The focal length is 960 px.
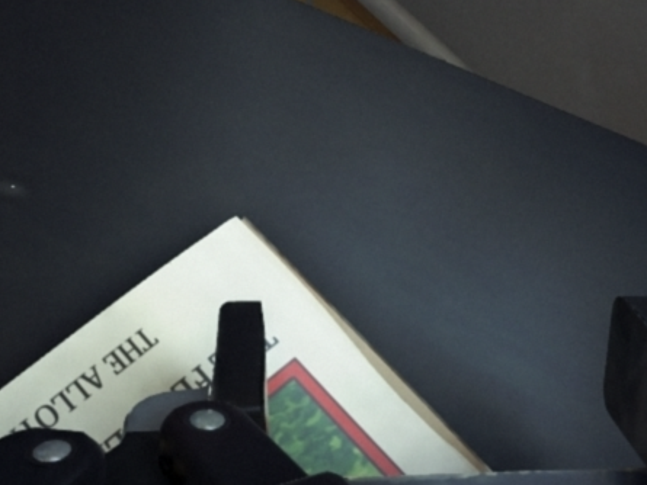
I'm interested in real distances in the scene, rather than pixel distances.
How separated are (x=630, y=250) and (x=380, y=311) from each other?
2.30 inches

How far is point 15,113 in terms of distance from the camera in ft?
0.72

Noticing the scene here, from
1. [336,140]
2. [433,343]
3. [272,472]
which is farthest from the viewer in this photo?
[336,140]

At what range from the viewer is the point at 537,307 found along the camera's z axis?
20.8 cm

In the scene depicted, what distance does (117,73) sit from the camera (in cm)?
22.8

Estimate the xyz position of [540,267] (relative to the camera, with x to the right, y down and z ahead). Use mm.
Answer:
(47, 6, 213)

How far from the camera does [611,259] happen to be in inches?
8.45

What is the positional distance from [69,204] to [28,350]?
3.5cm

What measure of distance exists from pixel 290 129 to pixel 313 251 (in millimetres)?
32

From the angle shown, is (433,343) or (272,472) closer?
(272,472)

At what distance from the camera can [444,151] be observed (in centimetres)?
22.4

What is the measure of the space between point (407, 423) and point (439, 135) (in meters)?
0.07

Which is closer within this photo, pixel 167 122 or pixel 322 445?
pixel 322 445

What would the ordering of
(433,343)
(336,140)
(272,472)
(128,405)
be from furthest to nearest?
(336,140) → (433,343) → (128,405) → (272,472)

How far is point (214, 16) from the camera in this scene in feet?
0.78

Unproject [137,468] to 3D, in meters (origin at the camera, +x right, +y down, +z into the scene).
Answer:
(-0.023, 0.028, 0.118)

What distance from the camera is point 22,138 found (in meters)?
0.22

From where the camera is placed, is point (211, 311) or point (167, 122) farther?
point (167, 122)

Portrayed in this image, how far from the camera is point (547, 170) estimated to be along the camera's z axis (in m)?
0.22

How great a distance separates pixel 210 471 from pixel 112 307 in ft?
0.29

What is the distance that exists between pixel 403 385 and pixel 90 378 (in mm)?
60

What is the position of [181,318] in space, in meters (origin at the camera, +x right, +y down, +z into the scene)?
(-0.028, 0.015, 0.190)

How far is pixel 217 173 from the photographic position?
0.22 meters
